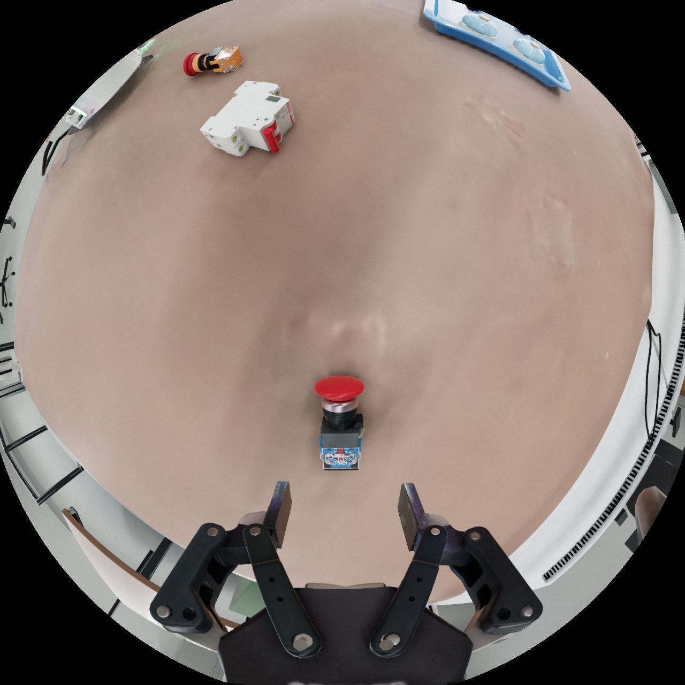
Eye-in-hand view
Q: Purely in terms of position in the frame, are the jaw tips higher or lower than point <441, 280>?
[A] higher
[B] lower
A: [B]
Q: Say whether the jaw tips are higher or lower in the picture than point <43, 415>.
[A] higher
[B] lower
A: [B]
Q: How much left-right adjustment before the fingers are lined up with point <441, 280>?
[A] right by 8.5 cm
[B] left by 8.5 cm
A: [A]
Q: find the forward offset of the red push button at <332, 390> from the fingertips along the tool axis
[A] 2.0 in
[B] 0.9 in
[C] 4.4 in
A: [A]
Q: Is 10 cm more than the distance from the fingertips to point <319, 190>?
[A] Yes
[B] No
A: [B]
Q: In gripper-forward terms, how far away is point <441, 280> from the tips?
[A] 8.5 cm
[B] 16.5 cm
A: [A]
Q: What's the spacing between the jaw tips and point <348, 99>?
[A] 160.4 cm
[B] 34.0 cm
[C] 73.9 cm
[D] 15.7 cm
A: [B]
